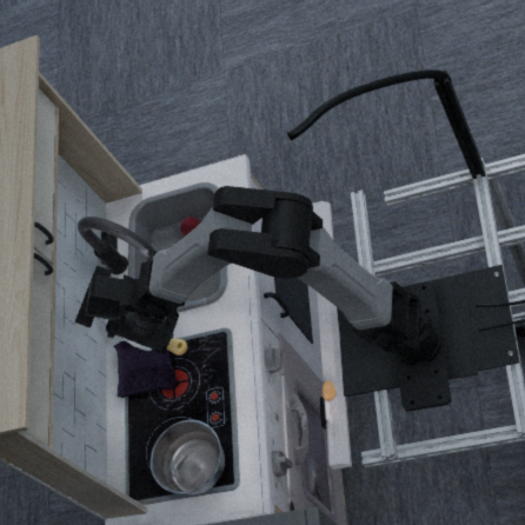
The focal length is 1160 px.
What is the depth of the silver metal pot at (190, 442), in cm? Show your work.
Real span ~ 11.9 cm
Opposite edges: (187, 420), (187, 494)
Span in the image = 494 - 420 = 74 px
Depth = focal length * real span / span in the image = 1160 * 11.9 / 74 = 186.5 cm
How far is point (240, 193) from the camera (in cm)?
144.6
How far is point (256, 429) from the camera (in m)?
1.81
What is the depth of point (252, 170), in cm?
282.1
